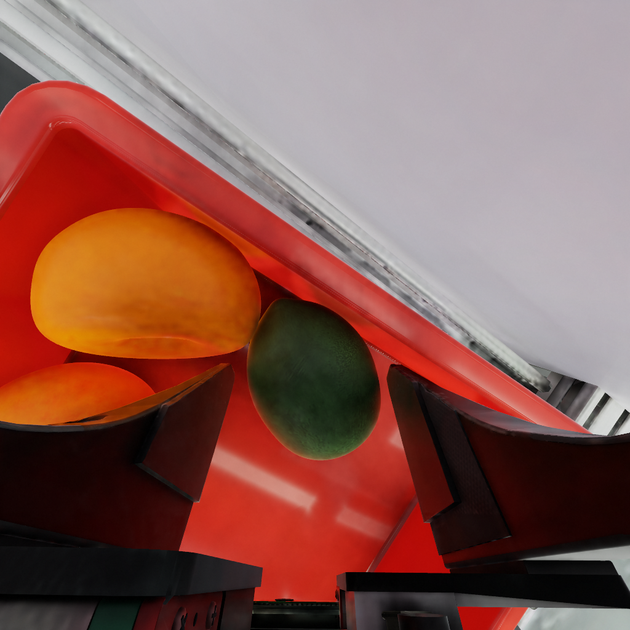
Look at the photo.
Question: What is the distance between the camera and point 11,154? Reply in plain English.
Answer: In this image, the depth of point 11,154 is roughly 8.1 centimeters.

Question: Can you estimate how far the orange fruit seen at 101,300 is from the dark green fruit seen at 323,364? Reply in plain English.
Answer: The actual distance between the dark green fruit seen at 323,364 and the orange fruit seen at 101,300 is close to 8.0 centimeters.

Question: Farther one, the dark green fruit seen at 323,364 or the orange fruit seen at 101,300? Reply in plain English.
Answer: Of the dark green fruit seen at 323,364 and the orange fruit seen at 101,300, the one farther from the camera is the dark green fruit.

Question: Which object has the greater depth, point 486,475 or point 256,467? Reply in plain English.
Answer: Of point 486,475 and point 256,467, the more remote from the camera is point 256,467.

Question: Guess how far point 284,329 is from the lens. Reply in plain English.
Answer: Seen from the camera, point 284,329 lies at a depth of 11.9 centimeters.

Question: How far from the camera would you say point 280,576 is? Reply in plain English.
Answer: The camera sees point 280,576 at a depth of 19.4 centimeters.

